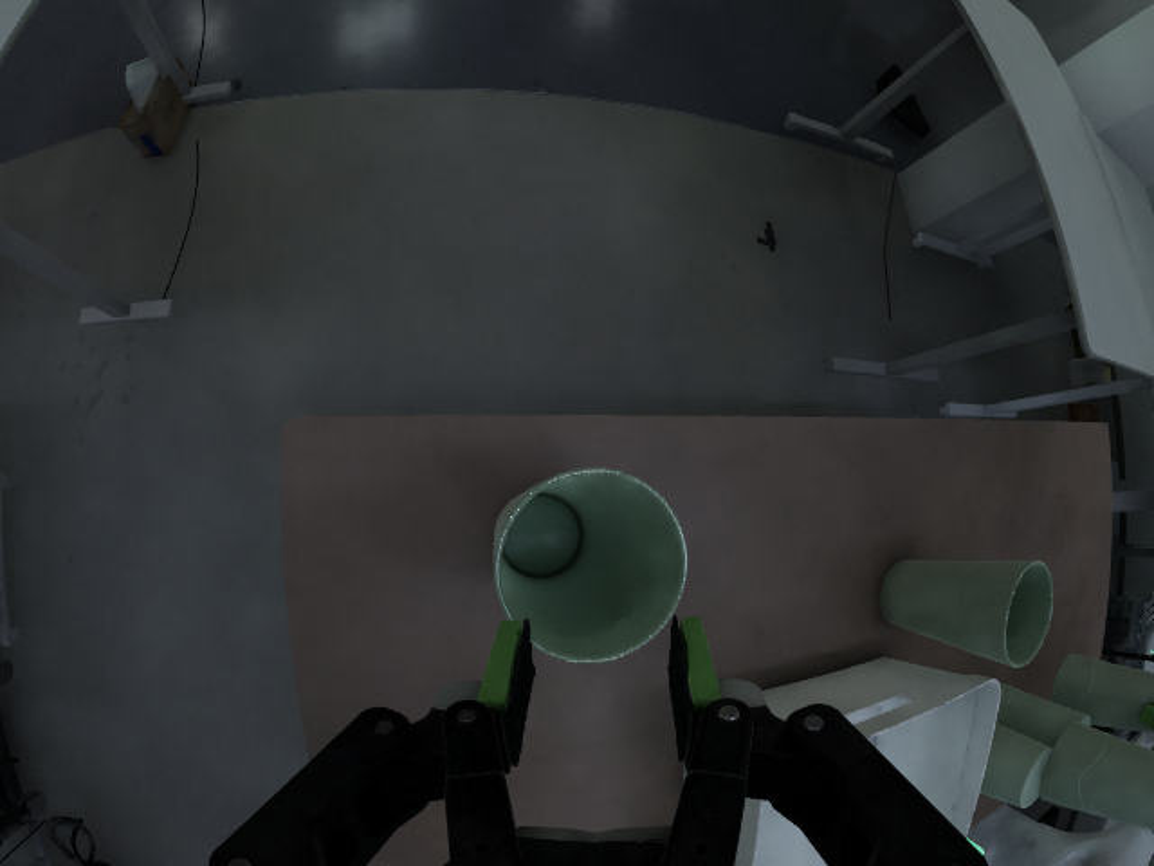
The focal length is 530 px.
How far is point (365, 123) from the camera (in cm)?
128.3
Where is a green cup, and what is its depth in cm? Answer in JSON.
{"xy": [559, 561], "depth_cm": 37.9}
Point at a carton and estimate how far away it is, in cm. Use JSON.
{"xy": [164, 119], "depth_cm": 104.3}
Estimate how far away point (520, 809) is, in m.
0.35
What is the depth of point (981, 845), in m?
0.54
